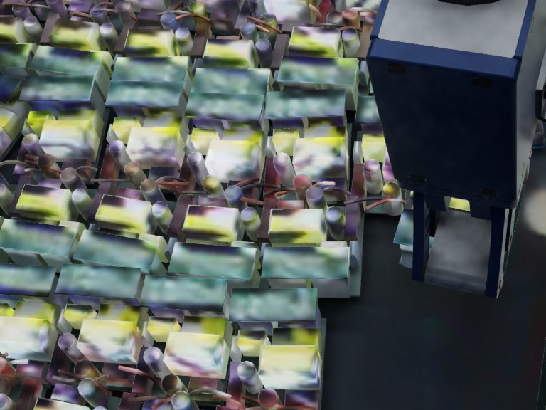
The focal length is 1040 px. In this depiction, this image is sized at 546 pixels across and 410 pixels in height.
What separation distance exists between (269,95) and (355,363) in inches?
5.91

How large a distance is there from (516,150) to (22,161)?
35.8 cm

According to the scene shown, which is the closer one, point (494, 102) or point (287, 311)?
point (494, 102)

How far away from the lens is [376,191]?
0.545m

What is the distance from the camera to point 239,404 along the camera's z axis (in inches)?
19.08

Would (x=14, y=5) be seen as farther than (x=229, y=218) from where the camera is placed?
Yes

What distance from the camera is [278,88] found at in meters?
0.582

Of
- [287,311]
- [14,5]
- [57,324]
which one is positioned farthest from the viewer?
[14,5]

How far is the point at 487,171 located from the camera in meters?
0.313

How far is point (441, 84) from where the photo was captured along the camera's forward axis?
0.274 metres

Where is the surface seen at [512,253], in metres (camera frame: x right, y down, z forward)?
(0.120, 0.024, 0.522)

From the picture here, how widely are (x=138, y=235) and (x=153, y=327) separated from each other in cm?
5.7

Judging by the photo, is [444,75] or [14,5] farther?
[14,5]

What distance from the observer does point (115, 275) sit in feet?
1.701

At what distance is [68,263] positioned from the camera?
1.776 ft

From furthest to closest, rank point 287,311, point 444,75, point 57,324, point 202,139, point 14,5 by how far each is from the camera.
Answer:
point 14,5
point 202,139
point 57,324
point 287,311
point 444,75

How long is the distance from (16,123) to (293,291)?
0.692 ft

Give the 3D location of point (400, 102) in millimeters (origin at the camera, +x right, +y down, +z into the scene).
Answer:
(36, -28, 290)

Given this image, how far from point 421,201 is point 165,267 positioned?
224 mm

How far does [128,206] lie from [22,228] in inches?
2.22

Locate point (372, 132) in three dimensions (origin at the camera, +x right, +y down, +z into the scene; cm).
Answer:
(5.3, -3.9, 55.1)

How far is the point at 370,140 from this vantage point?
1.775 ft

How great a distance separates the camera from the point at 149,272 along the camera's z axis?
0.524 m
